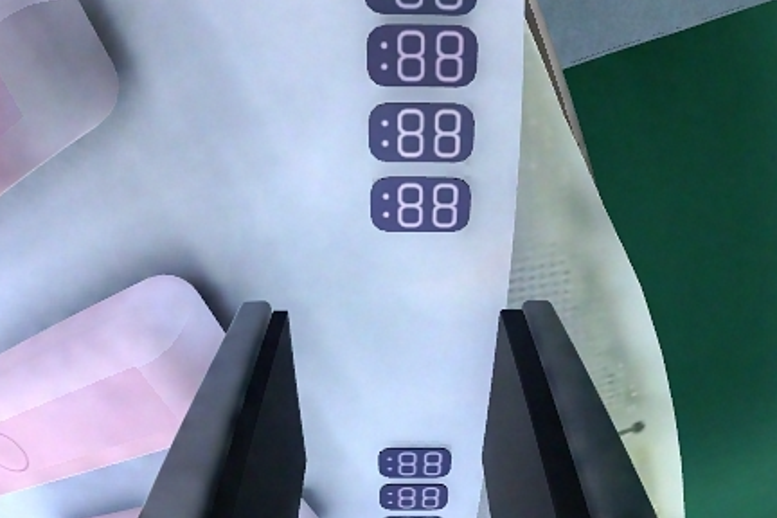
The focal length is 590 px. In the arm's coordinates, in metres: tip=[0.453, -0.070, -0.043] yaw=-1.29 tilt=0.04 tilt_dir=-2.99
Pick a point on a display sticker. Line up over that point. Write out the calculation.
Display sticker: pixel (421, 214)
Spot straight below the gripper: (396, 272)
Error right in the image ≈ 0.005 m
Error up in the image ≈ 0.012 m
Image right, in the arm's axes = (cos(yaw), sin(yaw)) = (cos(-1.29), sin(-1.29)) = (0.277, -0.961)
Image up, in the arm's axes = (-sin(yaw), cos(yaw)) = (0.961, 0.277)
Move = error right × image right + error up × image up = 0.005 × (0.277, -0.961) + 0.012 × (0.961, 0.277) = (0.013, -0.001) m
Goal = tip + move = (0.453, -0.070) + (0.013, -0.001) = (0.466, -0.071) m
Distance to move = √(0.013² + (-0.001)²) = 0.013 m
Lined up before the move (within 0.02 m)? 0.013 < 0.02, so yes
